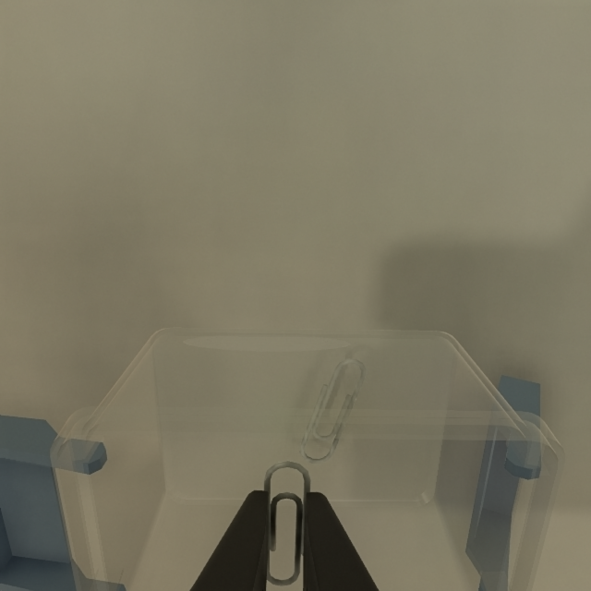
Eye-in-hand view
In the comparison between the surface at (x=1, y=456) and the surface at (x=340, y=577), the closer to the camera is the surface at (x=340, y=577).
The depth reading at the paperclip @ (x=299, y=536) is 0.108 m.
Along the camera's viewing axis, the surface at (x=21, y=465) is 0.113 m out.
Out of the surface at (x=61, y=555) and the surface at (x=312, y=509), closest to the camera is the surface at (x=312, y=509).
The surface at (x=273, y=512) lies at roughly 0.106 m from the camera.
